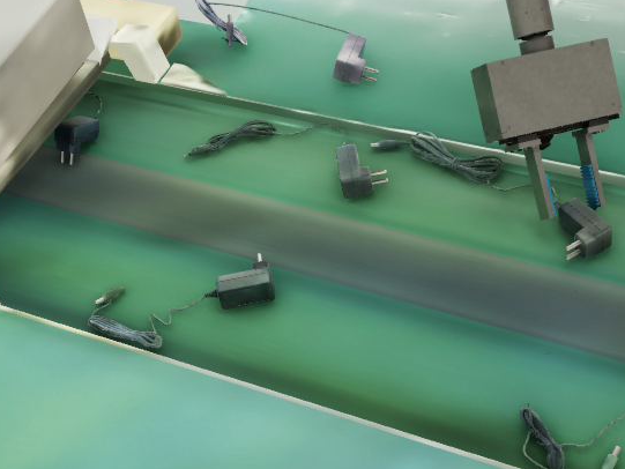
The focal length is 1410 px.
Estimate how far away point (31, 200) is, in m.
1.796
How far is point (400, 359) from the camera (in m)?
1.486
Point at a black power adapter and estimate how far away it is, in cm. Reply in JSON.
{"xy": [599, 238], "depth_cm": 150.0}
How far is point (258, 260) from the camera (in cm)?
159.2
